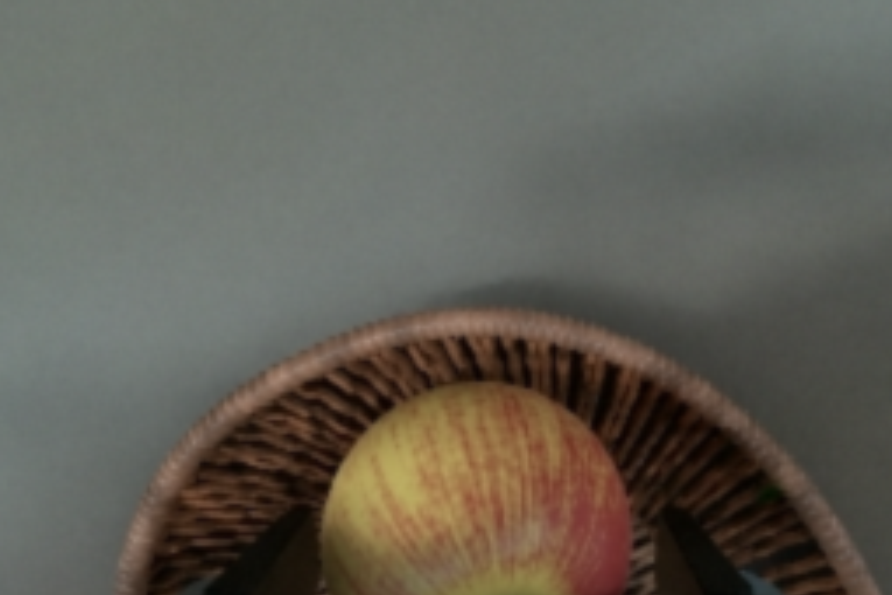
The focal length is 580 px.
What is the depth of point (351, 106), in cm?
16.0
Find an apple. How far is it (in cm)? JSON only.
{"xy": [519, 544], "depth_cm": 10.8}
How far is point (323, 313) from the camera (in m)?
0.172
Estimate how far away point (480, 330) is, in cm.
13.7
